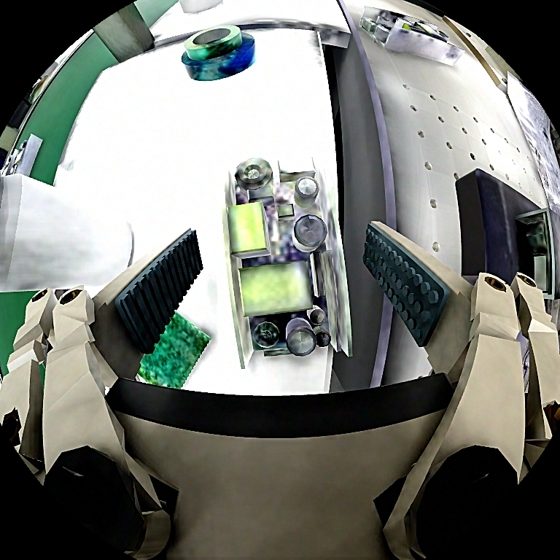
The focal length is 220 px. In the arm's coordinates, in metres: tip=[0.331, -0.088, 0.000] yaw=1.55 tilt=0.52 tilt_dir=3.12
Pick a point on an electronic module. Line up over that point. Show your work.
Electronic module: at (281, 227)
Going straight down, the gripper lands at: (281, 240)
Gap right in the image ≈ 0.000 m
Gap up in the image ≈ 0.007 m
Image right, in the arm's axes = (cos(yaw), sin(yaw)) = (cos(1.55), sin(1.55)) = (0.021, 1.000)
Image up, in the arm's axes = (-sin(yaw), cos(yaw)) = (-1.000, 0.021)
Move = gap right × image right + gap up × image up = 0.000 × (0.021, 1.000) + 0.007 × (-1.000, 0.021) = (-0.007, 0.000) m
Target = tip + move = (0.331, -0.088) + (-0.007, 0.000) = (0.324, -0.088) m
Distance to move = √((-0.007)² + 0.000²) = 0.007 m
Lined up before moving (within 0.02 m)? 0.007 < 0.02, so yes
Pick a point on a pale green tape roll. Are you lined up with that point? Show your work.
Pale green tape roll: at (233, 40)
Going straight down, the gripper lands at: (281, 240)
Gap right in the image ≈ -0.031 m
Gap up in the image ≈ 0.166 m
Image right, in the arm's axes = (cos(yaw), sin(yaw)) = (cos(1.55), sin(1.55)) = (0.021, 1.000)
Image up, in the arm's axes = (-sin(yaw), cos(yaw)) = (-1.000, 0.021)
Move = gap right × image right + gap up × image up = -0.031 × (0.021, 1.000) + 0.166 × (-1.000, 0.021) = (-0.167, -0.028) m
Target = tip + move = (0.331, -0.088) + (-0.167, -0.028) = (0.164, -0.116) m
Distance to move = √((-0.167)² + (-0.028)²) = 0.169 m
Lined up (within 0.02 m)? 0.169 ≥ 0.02, so no
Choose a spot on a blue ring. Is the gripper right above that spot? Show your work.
Blue ring: at (238, 57)
Going straight down, the gripper lands at: (281, 240)
Gap right in the image ≈ -0.028 m
Gap up in the image ≈ 0.154 m
Image right, in the arm's axes = (cos(yaw), sin(yaw)) = (cos(1.55), sin(1.55)) = (0.021, 1.000)
Image up, in the arm's axes = (-sin(yaw), cos(yaw)) = (-1.000, 0.021)
Move = gap right × image right + gap up × image up = -0.028 × (0.021, 1.000) + 0.154 × (-1.000, 0.021) = (-0.155, -0.025) m
Target = tip + move = (0.331, -0.088) + (-0.155, -0.025) = (0.176, -0.113) m
Distance to move = √((-0.155)² + (-0.025)²) = 0.157 m
Lined up (within 0.02 m)? 0.157 ≥ 0.02, so no
